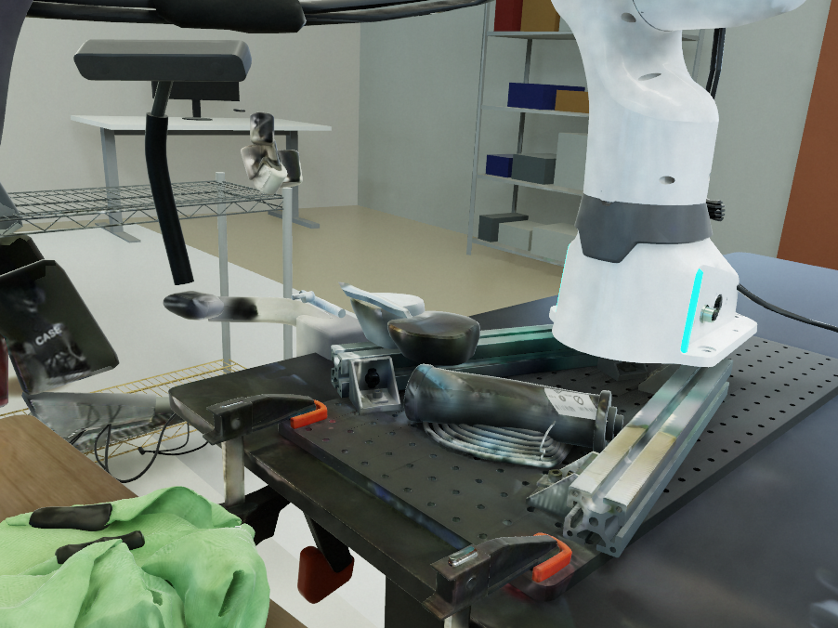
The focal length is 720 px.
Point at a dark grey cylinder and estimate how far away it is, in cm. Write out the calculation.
Pixel: (527, 414)
Edges: (404, 404), (613, 435)
Apparent span = sqrt((613 - 404)^2 + (435 - 404)^2) = 211 px
Real span ≈ 17.5 cm
Distance = focal length * real span / apparent span = 720 * 17.5 / 211 = 59.7 cm
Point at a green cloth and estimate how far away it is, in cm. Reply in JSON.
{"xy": [144, 608], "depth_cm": 37.6}
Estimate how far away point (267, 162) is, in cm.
70.8
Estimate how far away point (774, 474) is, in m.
0.609
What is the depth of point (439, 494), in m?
0.530
